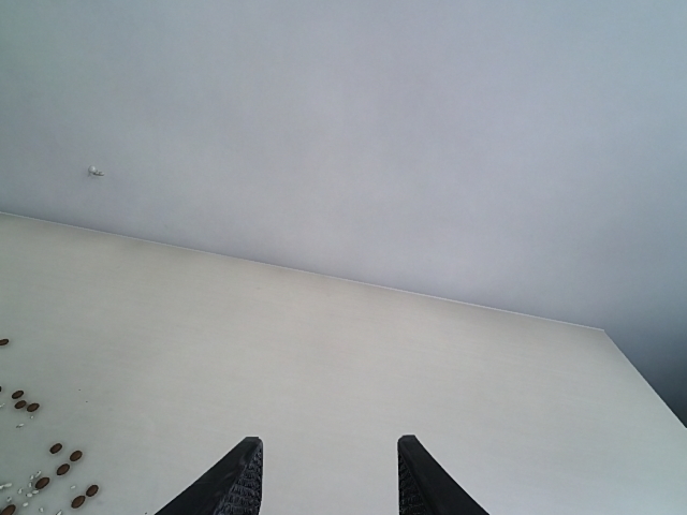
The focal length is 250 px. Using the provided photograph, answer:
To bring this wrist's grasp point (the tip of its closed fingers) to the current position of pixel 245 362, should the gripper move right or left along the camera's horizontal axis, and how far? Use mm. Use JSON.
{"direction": "left", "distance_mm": 120}

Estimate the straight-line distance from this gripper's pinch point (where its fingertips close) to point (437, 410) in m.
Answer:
0.28

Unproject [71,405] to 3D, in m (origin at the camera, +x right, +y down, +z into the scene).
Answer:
(-0.276, 0.150, 0.250)

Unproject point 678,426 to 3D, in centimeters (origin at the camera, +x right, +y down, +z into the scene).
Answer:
(45.0, 22.7, 33.1)

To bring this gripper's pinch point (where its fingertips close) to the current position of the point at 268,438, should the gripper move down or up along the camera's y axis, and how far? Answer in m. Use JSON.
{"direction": "down", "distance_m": 0.119}

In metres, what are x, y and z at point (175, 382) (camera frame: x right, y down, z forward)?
(-0.191, 0.142, 0.281)

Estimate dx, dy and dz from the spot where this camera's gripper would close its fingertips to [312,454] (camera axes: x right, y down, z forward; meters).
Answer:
(-0.026, 0.132, 0.169)

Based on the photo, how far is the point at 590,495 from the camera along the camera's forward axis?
0.26m

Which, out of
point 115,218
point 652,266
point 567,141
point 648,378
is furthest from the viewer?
point 648,378

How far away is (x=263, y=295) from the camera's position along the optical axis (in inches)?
15.77

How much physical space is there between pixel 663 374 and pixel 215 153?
0.94m

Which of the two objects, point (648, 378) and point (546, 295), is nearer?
point (546, 295)

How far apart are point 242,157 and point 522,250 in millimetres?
440

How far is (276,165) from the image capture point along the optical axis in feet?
1.14

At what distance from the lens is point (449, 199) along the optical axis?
34.7cm

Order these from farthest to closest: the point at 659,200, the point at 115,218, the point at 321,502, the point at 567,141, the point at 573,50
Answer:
the point at 115,218, the point at 659,200, the point at 567,141, the point at 573,50, the point at 321,502

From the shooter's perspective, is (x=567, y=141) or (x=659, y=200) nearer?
(x=567, y=141)

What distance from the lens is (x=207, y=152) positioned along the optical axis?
0.35 metres

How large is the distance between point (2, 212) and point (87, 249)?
0.22 meters

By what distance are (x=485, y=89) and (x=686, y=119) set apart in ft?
0.71

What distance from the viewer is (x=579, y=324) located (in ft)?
1.50

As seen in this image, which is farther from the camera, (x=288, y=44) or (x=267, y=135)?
(x=267, y=135)

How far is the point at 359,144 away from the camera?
318 millimetres

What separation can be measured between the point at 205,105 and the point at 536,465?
573 mm

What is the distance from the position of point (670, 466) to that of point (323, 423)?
41.2 cm

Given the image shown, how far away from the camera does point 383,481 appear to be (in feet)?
0.79

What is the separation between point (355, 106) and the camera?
29.4 cm
